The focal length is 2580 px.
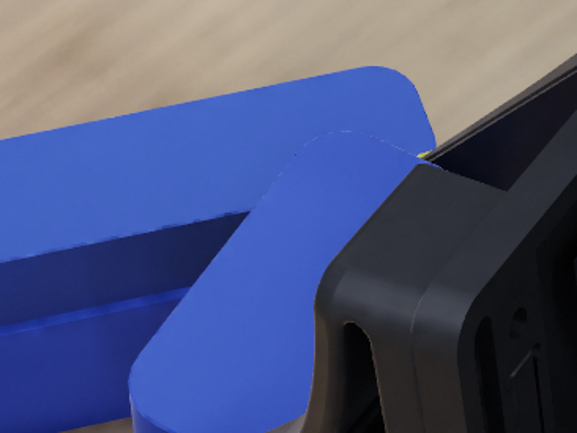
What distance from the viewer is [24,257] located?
0.465m

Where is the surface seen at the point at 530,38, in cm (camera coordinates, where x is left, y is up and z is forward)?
(-5.4, 3.9, 57.4)

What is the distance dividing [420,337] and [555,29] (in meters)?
0.336

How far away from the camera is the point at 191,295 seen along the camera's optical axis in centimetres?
36.8

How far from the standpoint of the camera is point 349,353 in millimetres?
259

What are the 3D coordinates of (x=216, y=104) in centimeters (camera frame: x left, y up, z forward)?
(1.4, 2.1, 48.6)

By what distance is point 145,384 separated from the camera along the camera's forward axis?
1.176 feet

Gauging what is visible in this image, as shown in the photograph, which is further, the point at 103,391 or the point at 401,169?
the point at 103,391

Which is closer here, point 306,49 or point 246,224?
point 246,224

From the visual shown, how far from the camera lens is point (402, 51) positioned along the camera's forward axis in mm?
572

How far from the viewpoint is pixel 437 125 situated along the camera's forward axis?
1.835 feet

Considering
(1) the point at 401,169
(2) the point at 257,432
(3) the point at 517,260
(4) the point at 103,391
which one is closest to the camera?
(3) the point at 517,260

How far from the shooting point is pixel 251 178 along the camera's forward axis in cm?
47.6

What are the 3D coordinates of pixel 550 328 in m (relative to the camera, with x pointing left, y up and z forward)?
(-0.027, -0.012, 0.267)

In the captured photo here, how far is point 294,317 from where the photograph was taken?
365 millimetres

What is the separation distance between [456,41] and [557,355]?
308 millimetres

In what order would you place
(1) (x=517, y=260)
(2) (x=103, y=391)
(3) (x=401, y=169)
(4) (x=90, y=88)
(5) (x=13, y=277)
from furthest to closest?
1. (4) (x=90, y=88)
2. (2) (x=103, y=391)
3. (5) (x=13, y=277)
4. (3) (x=401, y=169)
5. (1) (x=517, y=260)

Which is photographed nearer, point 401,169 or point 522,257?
point 522,257

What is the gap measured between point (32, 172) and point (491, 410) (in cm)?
23.0

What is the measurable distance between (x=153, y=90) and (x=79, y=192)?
0.310 feet

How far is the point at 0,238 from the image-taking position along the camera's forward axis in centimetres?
46.7

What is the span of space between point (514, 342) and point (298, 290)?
0.114m
